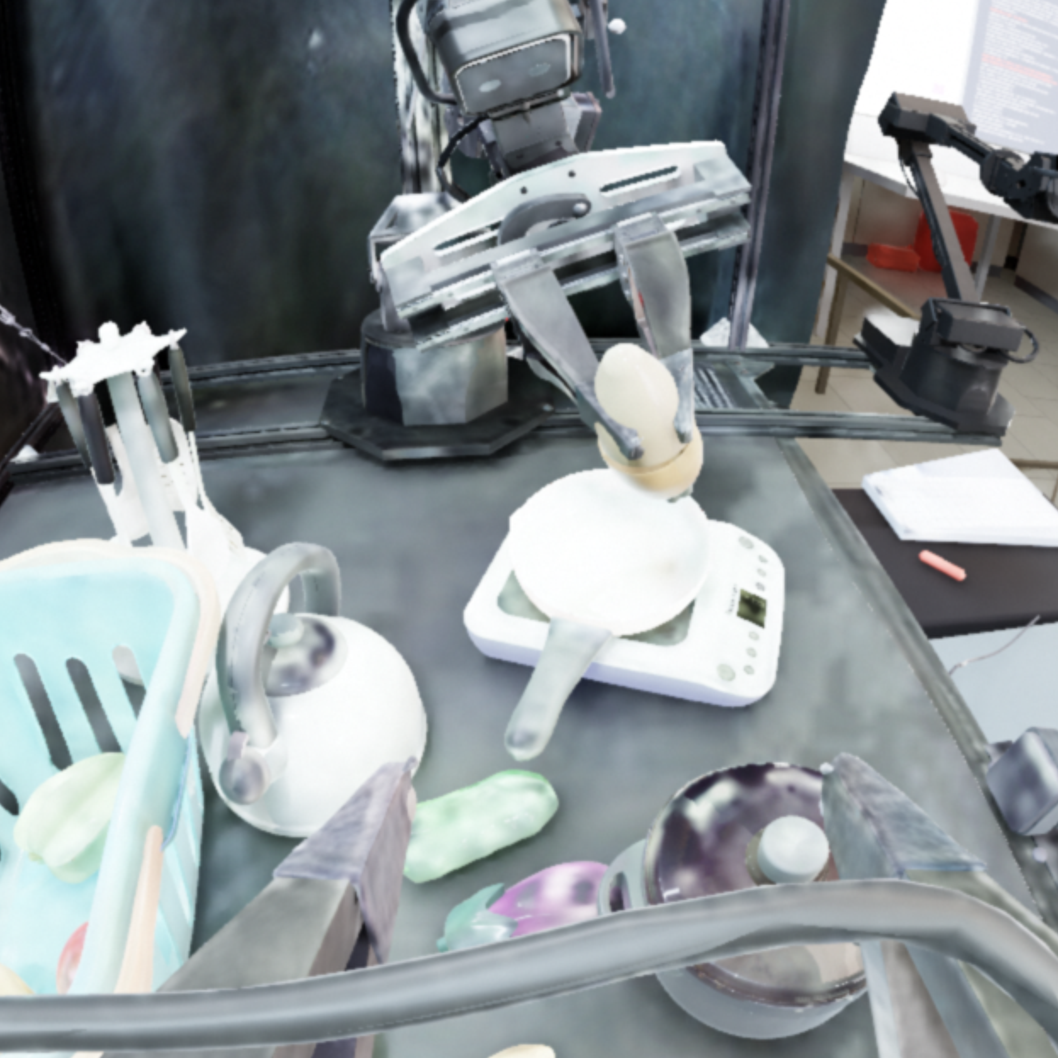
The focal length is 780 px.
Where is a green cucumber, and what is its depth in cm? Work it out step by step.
Position in the image: (476, 829)
Edge pixels: (459, 789), (488, 854)
Size in the image = √((488 - 459)² + (854 - 789)²) = 71 px
Real size ≈ 3.3 cm
Distance from the camera = focal length · real size / size in the image = 780 · 3.3 / 71 = 36.3 cm
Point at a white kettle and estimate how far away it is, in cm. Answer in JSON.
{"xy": [277, 753], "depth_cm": 33.4}
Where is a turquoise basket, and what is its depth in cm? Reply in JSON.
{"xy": [180, 627], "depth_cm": 28.1}
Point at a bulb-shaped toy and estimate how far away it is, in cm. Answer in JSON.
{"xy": [630, 394], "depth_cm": 25.4}
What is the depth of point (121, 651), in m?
0.436
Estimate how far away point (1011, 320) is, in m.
0.674
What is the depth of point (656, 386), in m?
0.255
